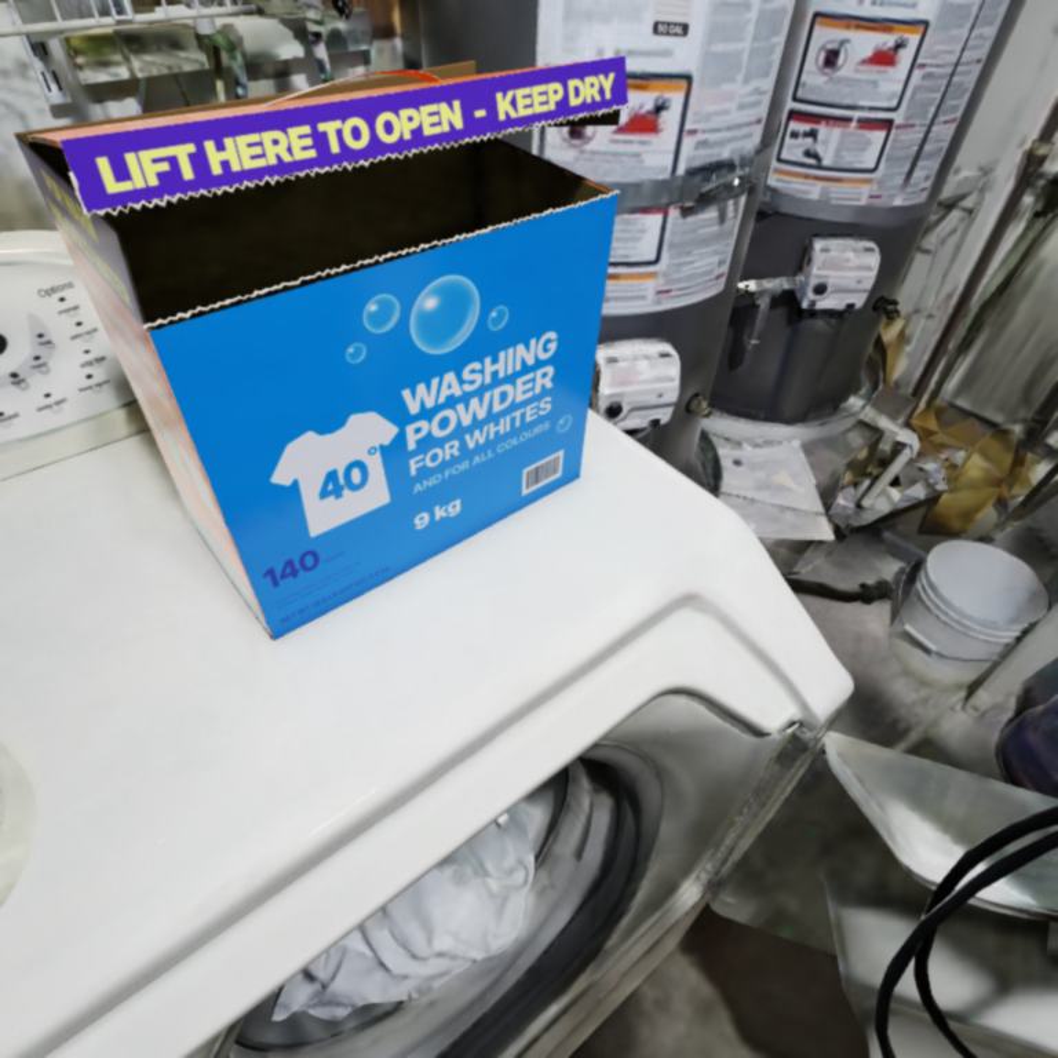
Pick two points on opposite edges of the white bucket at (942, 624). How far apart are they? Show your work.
Physical size ≈ 33.8 cm
Opposite edges: (902, 665), (1012, 555)
Size in pixels = √((1012 − 902)² + (665 − 555)²) = 156 px
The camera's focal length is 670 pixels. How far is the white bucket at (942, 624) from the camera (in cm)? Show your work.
Depth = focal length × physical size / size in pixels = 670 × 33.8 / 156 = 145.2 cm
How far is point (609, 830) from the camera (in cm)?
78.6
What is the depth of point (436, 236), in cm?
52.0
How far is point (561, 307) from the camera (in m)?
0.445
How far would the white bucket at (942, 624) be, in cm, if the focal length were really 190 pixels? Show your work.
Depth = focal length × physical size / size in pixels = 190 × 33.8 / 156 = 41.2 cm
